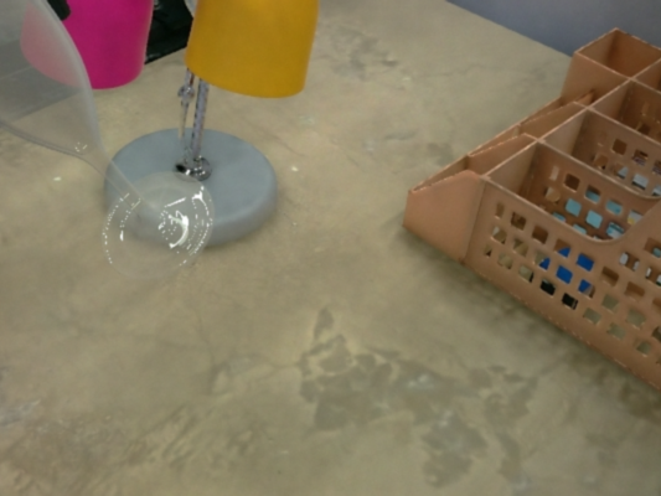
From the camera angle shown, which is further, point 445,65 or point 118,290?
point 445,65

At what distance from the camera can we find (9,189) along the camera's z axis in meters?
0.79

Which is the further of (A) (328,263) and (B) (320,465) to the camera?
(A) (328,263)

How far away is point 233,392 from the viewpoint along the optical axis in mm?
652

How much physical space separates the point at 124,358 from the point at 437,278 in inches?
10.35

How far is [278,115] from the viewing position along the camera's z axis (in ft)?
3.03

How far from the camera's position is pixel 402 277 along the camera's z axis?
0.76 m

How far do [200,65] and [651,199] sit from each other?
36.5 cm

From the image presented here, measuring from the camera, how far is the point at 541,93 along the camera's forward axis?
3.329 ft

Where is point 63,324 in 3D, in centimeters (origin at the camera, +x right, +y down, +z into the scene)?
(-19.6, 5.6, 68.2)

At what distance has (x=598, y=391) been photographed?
0.69m

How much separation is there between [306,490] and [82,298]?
234 millimetres

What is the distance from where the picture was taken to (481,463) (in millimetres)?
631

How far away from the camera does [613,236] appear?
0.80 meters

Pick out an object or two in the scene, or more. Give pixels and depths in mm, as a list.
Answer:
- light brown file organizer (593, 112): 821 mm

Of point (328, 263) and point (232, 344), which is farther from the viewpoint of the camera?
point (328, 263)

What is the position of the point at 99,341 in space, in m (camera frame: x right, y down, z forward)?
(-0.167, 0.068, 0.673)

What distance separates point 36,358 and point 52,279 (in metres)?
0.08
